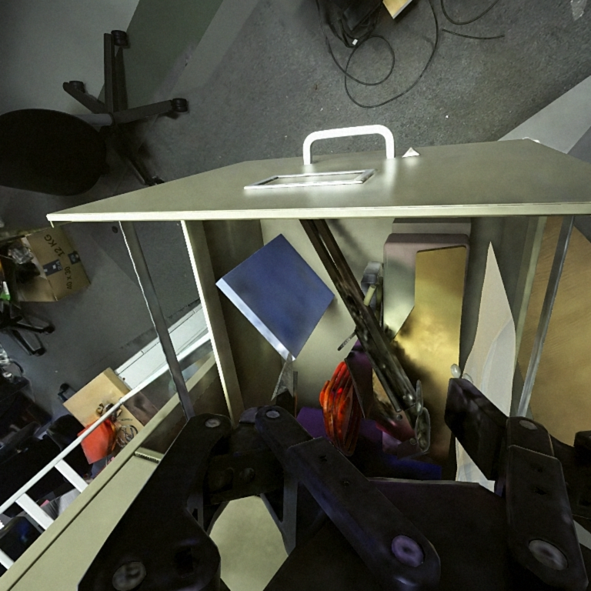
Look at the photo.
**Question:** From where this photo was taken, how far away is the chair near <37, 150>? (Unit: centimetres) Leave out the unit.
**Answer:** 138.3

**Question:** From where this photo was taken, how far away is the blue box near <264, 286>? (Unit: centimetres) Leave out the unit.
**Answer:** 43.0

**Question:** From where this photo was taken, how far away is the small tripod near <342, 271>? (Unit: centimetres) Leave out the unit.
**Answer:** 41.7

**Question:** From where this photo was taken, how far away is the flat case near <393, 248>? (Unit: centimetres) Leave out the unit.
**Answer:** 36.0

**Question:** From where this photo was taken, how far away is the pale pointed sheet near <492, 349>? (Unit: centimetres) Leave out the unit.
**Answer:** 27.1

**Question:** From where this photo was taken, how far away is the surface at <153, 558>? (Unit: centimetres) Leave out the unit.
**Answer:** 6.4

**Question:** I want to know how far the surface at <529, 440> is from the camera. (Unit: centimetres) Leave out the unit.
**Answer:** 10.4

